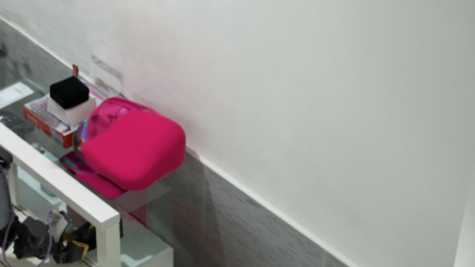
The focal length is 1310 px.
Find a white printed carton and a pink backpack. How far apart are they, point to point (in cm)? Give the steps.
White printed carton: pixel (75, 118), depth ≈ 368.5 cm
Pink backpack: pixel (116, 139), depth ≈ 357.4 cm
Difference in the image plane ≈ 13.7 cm
Depth difference = 368.5 − 357.4 = 11.1 cm
Straight-line distance = √(difference in the image plane² + depth difference²) = √(13.7² + 11.1²) = 17.6 cm
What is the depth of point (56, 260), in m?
3.571
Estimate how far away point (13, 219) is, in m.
3.512
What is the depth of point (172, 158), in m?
3.540
